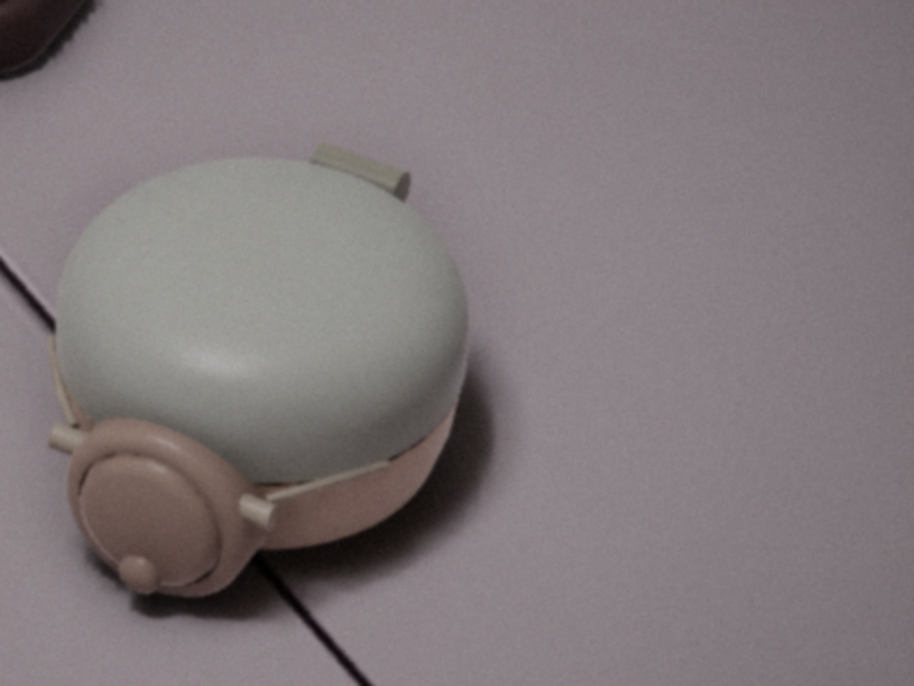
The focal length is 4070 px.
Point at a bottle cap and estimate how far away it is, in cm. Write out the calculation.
Location: (196, 314)
Edge pixels: (48, 441), (459, 271)
Size in pixels = √((459 - 48)² + (441 - 271)²) = 445 px
Real size ≈ 6.4 cm
Depth = focal length · real size / size in pixels = 4070 · 6.4 / 445 = 58.5 cm
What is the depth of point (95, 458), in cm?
57.5
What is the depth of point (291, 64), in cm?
66.4
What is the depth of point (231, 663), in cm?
58.0
